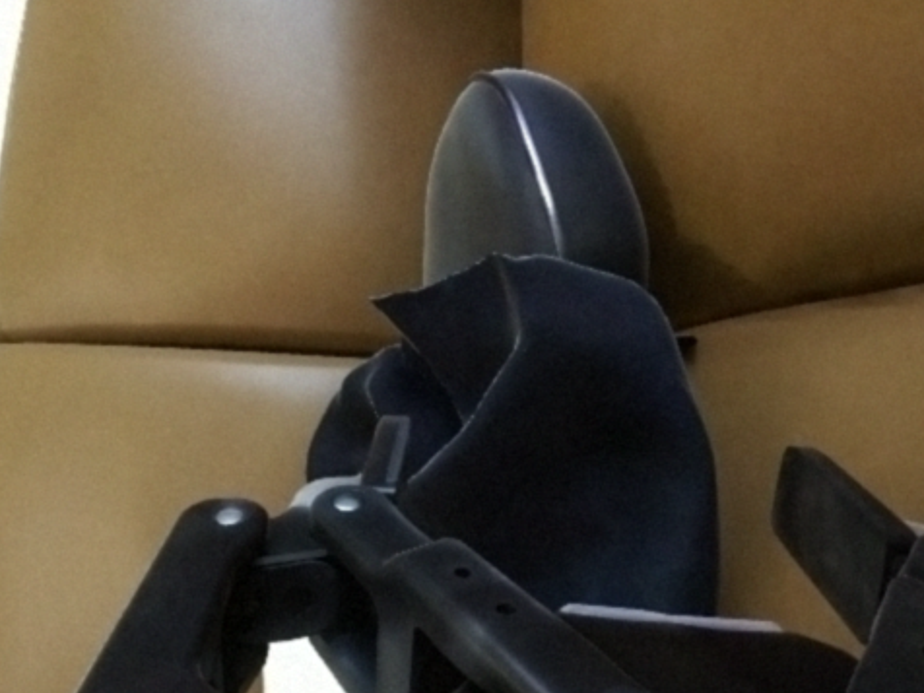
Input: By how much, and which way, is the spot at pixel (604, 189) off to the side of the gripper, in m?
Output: Right 0.028 m.
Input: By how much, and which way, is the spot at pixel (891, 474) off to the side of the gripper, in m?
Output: Right 0.088 m.
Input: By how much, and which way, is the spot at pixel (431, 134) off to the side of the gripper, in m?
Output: Left 0.063 m.
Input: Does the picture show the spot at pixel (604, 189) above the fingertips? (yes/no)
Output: Yes.
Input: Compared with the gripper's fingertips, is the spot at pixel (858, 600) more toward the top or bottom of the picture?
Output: Bottom.
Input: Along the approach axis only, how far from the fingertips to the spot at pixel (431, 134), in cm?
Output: Approximately 39.7 cm.
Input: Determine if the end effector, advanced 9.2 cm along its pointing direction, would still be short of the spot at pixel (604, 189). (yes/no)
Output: Yes.
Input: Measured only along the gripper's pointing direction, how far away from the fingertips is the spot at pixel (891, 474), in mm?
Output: Approximately 16 mm.
